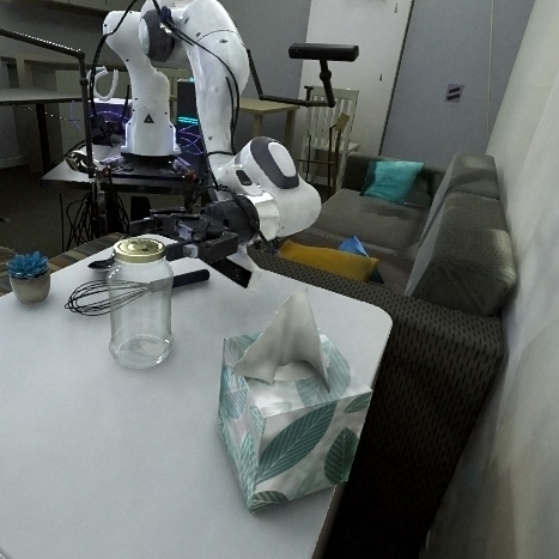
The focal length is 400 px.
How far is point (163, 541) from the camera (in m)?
0.366
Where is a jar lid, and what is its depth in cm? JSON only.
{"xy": [147, 253], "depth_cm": 50.7}
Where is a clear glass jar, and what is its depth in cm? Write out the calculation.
Pixel: (131, 283)
Opposite edges: (110, 313), (170, 313)
Size in pixels = 170 - 110 = 60 px
Real size ≈ 7.9 cm
Depth = focal length × real size / size in pixels = 400 × 7.9 / 60 = 52.7 cm
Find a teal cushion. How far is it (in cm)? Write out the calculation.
Pixel: (395, 189)
Opposite edges: (367, 173), (412, 184)
Size in pixels = √((412 - 367)² + (184 - 173)²) = 46 px
Real size ≈ 21.7 cm
Depth = focal length × real size / size in pixels = 400 × 21.7 / 46 = 188.7 cm
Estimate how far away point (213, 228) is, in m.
0.577
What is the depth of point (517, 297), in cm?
81.8
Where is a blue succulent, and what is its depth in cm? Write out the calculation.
Pixel: (24, 286)
Opposite edges: (25, 255), (35, 303)
Size in pixels = √((35 - 25)² + (303 - 255)²) = 49 px
Real size ≈ 8.4 cm
Depth = focal length × real size / size in pixels = 400 × 8.4 / 49 = 68.6 cm
